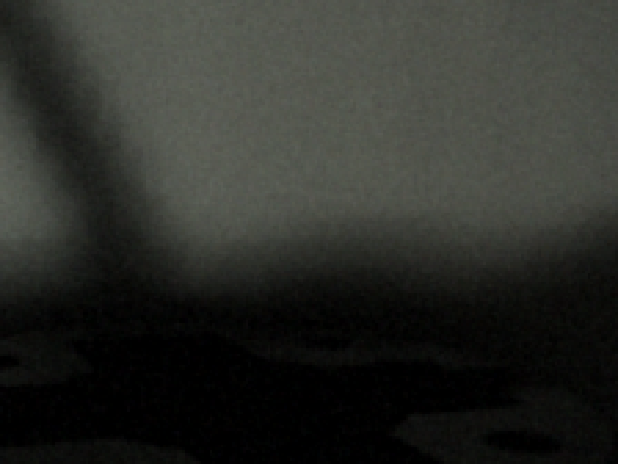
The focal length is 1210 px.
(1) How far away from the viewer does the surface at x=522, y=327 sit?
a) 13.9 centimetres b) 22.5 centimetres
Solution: a
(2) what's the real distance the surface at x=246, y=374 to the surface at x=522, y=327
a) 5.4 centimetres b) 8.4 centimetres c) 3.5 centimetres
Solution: c
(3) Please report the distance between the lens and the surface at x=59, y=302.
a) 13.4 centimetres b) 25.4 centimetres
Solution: a
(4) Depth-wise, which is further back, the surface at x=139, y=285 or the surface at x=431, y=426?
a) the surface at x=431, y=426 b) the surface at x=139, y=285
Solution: b
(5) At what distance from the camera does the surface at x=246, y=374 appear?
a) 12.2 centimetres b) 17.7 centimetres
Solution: a
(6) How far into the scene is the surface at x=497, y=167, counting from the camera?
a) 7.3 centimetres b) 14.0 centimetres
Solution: b
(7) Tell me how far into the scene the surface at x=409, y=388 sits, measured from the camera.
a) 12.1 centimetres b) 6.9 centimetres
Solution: a
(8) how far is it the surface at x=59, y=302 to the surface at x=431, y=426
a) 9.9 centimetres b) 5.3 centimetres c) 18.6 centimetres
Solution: b
